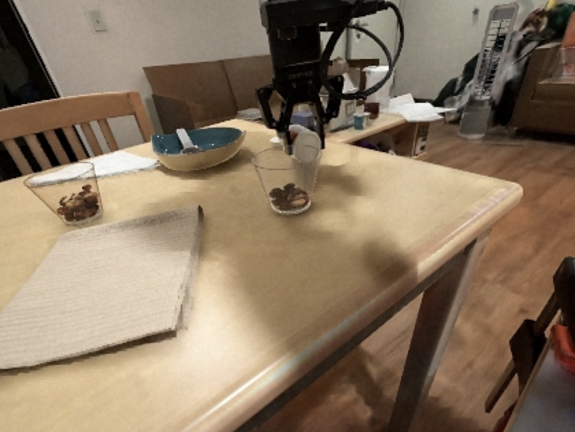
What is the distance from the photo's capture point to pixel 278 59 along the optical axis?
17.91 inches

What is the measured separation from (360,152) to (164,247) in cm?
39.4

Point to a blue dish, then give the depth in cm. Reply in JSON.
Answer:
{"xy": [167, 146], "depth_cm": 66.4}

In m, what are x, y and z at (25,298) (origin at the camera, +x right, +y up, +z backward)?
(-0.257, -0.084, -0.271)

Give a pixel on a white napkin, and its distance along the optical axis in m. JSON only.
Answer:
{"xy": [138, 163], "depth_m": 0.626}

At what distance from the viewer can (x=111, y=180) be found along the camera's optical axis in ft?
1.898

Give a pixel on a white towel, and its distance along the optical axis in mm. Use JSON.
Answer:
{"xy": [158, 266], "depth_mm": 302}

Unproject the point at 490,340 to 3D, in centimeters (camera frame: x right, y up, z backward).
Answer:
(73.2, -46.6, -103.6)

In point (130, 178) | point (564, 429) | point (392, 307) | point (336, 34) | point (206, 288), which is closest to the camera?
point (564, 429)

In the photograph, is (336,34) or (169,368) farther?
(336,34)

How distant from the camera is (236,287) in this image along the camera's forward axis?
28.0 cm

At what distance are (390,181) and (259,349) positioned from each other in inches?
13.07

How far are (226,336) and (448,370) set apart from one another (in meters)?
1.025

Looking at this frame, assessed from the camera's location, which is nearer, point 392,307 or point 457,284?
point 392,307

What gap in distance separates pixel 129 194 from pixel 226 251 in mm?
278

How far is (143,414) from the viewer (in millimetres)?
176

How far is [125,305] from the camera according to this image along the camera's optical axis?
0.251 meters

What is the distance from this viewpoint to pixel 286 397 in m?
0.266

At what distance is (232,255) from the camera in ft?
1.071

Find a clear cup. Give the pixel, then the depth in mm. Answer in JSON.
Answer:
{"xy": [288, 191], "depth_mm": 370}

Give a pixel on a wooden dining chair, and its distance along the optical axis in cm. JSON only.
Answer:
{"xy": [121, 102], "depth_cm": 90.0}

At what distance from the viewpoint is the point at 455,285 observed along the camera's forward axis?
1.518 ft
